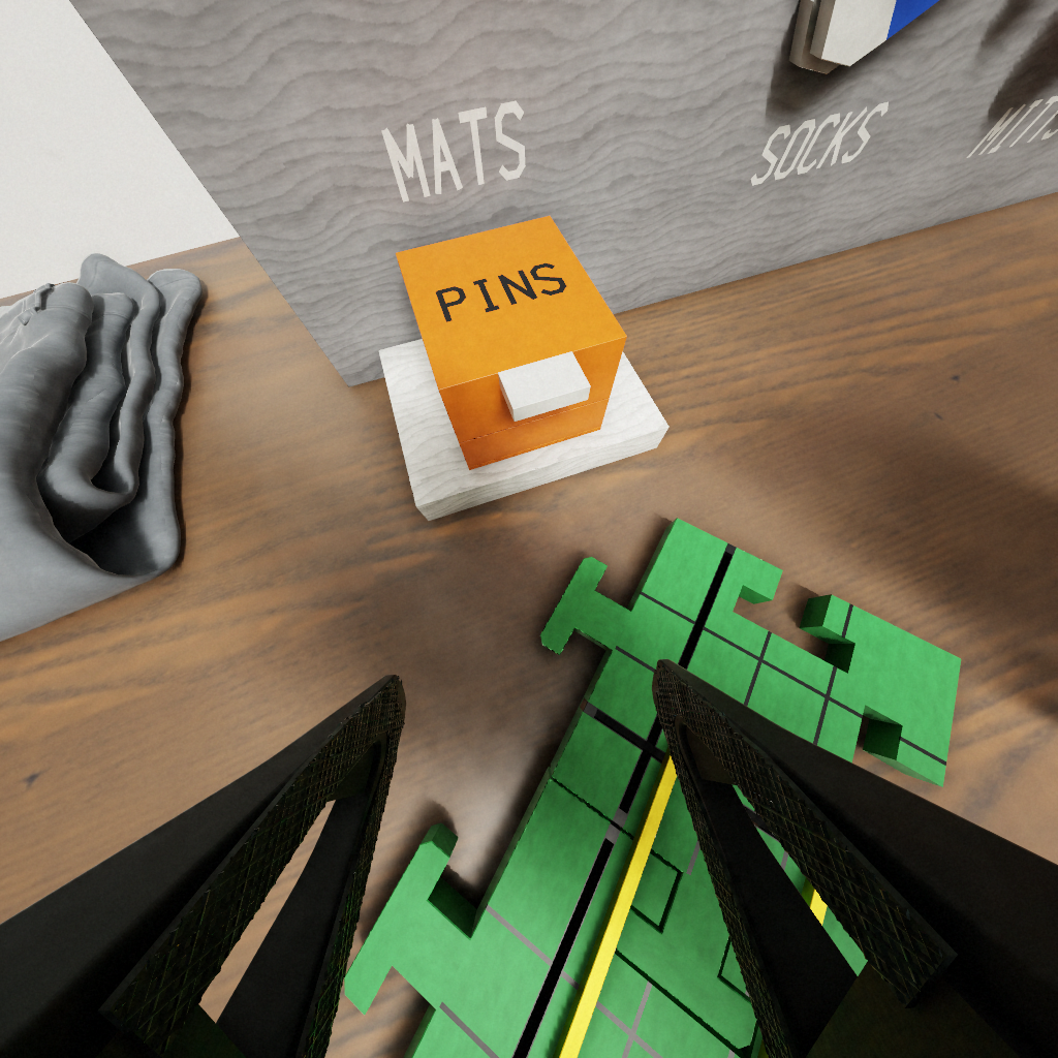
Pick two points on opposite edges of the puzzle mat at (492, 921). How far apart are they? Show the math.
Actual size ≈ 6.9 cm
Edge pixels: (405, 871), (583, 973)
Size in pixels = sqrt((583 - 405)^2 + (973 - 871)^2) = 205 px
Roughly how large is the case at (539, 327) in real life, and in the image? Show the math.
Actual size ≈ 7.5 cm
Edge pixels: (429, 362), (607, 306)
Size in pixels = sqrt((607 - 429)^2 + (362 - 306)^2) = 187 px
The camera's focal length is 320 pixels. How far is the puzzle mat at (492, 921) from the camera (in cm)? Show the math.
Distance = focal length * actual size / size in pixels = 320 * 6.9 / 205 = 10.8 cm
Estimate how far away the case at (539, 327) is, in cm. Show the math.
Distance = focal length * actual size / size in pixels = 320 * 7.5 / 187 = 12.8 cm
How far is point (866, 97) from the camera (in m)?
0.170
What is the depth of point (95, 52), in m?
0.196
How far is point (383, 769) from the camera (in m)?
0.073
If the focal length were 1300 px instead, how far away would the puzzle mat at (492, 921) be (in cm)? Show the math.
Distance = focal length * actual size / size in pixels = 1300 * 6.9 / 205 = 43.8 cm
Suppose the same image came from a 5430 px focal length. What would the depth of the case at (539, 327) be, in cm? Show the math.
Distance = focal length * actual size / size in pixels = 5430 * 7.5 / 187 = 217.8 cm
